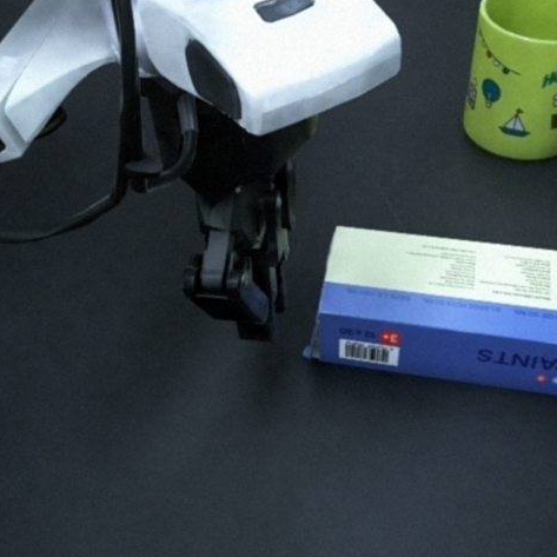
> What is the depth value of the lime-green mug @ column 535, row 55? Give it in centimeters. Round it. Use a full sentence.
Measured from the camera, the lime-green mug @ column 535, row 55 is 57cm away.
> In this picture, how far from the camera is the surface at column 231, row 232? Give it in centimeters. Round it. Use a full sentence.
From where the picture was taken, the surface at column 231, row 232 is about 39cm away.
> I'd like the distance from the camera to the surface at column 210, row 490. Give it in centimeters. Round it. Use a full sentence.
The surface at column 210, row 490 lies at roughly 44cm from the camera.
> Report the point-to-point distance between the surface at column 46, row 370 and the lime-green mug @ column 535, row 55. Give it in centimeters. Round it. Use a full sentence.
The distance from the surface at column 46, row 370 to the lime-green mug @ column 535, row 55 is 37cm.
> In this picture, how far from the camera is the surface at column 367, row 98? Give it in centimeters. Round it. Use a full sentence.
Along the camera's viewing axis, the surface at column 367, row 98 is 69cm out.
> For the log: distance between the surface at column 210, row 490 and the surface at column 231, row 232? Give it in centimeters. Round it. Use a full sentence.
From the surface at column 210, row 490 to the surface at column 231, row 232 it is 14cm.
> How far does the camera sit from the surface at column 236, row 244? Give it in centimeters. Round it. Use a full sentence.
In this image, the depth of the surface at column 236, row 244 is roughly 40cm.
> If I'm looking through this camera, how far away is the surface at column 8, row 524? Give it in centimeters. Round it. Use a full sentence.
The z-distance from the camera to the surface at column 8, row 524 is 43cm.
